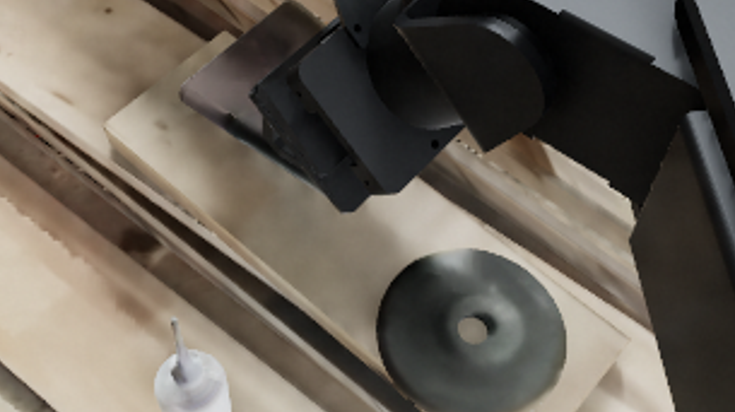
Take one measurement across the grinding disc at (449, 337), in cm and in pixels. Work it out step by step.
Actual size ≈ 10.3 cm
Edge pixels: (375, 337), (566, 337)
Size in pixels = 566 - 375 = 191 px
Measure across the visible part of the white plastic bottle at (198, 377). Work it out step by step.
Actual size ≈ 3.9 cm
Edge pixels: (154, 392), (223, 369)
Size in pixels = √((223 - 154)² + (392 - 369)²) = 73 px
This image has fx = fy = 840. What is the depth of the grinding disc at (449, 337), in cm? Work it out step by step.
Distance from the camera = focal length × actual size / size in pixels = 840 × 10.3 / 191 = 45.3 cm
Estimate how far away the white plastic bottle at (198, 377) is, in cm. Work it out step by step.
Distance from the camera = focal length × actual size / size in pixels = 840 × 3.9 / 73 = 44.9 cm
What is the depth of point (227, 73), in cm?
43.8
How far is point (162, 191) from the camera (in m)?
0.509
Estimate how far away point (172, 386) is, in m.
0.449
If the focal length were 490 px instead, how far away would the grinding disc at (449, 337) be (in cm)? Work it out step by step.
Distance from the camera = focal length × actual size / size in pixels = 490 × 10.3 / 191 = 26.4 cm
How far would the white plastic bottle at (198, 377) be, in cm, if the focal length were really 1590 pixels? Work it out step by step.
Distance from the camera = focal length × actual size / size in pixels = 1590 × 3.9 / 73 = 84.9 cm
